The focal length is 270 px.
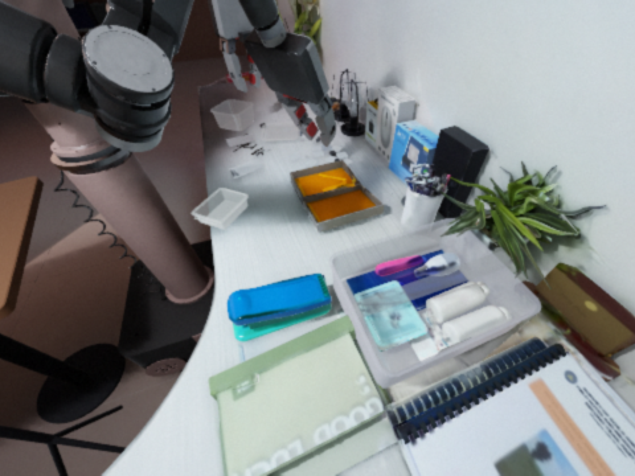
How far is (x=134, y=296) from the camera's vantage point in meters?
1.169

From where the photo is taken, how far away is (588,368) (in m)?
0.395

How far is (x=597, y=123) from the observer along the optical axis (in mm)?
356

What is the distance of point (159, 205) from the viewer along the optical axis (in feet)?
2.848

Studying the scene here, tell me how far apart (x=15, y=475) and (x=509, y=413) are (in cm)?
155.3

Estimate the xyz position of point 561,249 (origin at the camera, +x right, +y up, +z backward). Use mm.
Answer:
(453, -21, -451)

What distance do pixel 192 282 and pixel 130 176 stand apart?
0.467 metres

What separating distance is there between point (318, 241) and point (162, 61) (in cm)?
42.9

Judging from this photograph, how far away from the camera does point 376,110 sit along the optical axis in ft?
2.751

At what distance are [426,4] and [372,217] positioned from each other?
0.512m

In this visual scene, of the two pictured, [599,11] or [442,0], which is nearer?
[599,11]

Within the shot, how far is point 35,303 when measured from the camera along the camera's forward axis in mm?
1491

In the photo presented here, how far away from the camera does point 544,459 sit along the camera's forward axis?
312 millimetres

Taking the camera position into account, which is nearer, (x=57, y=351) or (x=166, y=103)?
(x=166, y=103)

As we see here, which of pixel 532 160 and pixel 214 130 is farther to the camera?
pixel 214 130

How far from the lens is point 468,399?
0.358 meters

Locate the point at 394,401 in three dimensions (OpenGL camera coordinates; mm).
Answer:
(124, -253, -404)
